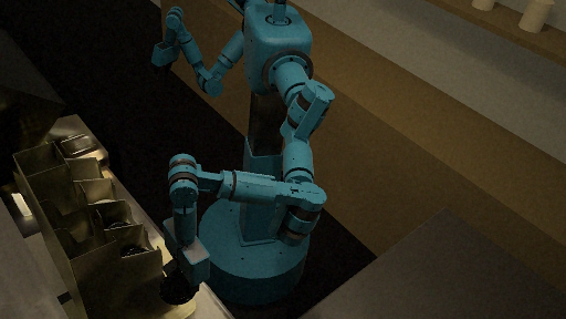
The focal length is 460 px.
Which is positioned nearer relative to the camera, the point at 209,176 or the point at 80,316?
the point at 209,176

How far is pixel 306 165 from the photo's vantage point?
1.208 m

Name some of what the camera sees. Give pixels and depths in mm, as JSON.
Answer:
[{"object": "open-topped metal container", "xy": [88, 279], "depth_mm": 1056}]

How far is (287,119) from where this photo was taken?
139.7cm

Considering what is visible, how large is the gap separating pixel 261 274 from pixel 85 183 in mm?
1070

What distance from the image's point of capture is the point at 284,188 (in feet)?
3.411

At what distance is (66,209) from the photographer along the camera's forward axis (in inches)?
50.86

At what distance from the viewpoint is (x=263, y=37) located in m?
1.485

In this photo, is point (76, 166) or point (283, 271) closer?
point (76, 166)

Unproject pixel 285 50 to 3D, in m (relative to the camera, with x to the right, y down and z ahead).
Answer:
(0.009, -0.346, 1.471)

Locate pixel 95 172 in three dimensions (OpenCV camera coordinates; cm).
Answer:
(-56.9, 3.9, 140.7)

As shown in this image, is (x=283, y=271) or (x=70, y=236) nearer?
(x=70, y=236)

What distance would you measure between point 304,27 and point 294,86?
10.86 inches

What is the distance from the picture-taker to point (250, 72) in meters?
1.632

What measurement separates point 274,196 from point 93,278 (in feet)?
1.517

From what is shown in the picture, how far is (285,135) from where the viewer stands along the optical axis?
138.5cm

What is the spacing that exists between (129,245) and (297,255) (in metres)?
1.140

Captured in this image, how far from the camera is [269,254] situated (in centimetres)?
222.3
